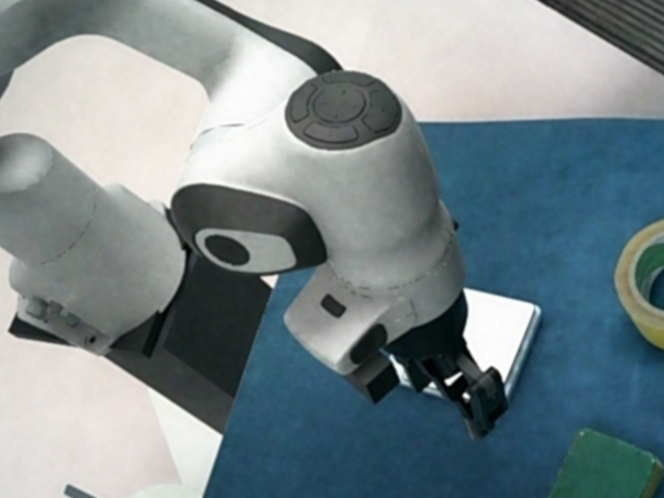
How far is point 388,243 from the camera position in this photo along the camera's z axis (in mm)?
755

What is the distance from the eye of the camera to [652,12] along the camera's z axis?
1487mm

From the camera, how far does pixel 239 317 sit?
4.473ft

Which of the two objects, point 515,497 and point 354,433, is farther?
point 354,433

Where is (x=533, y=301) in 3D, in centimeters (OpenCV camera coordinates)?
(18.0, 4.7, 107.3)

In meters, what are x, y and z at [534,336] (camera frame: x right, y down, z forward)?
(0.178, 0.077, 1.057)

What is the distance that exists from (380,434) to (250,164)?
1.355 ft

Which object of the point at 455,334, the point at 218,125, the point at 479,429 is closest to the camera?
the point at 218,125

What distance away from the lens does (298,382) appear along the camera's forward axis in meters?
1.151

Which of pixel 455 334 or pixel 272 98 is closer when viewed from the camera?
pixel 272 98

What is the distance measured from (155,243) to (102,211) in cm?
8.5

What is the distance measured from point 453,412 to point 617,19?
676 mm

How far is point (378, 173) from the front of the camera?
71.5 centimetres

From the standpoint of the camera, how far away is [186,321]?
4.212 ft

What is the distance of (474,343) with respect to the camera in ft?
3.482

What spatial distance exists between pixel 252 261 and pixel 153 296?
0.492 metres

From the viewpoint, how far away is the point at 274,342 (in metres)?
1.186

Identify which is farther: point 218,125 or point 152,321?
point 152,321

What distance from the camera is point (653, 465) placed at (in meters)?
0.927

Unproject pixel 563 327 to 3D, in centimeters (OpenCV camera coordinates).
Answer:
(20.2, 6.8, 104.8)

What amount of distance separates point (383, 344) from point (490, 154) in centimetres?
41.2

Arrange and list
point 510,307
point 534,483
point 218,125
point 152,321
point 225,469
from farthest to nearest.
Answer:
point 152,321, point 225,469, point 510,307, point 534,483, point 218,125

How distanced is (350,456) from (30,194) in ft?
1.256
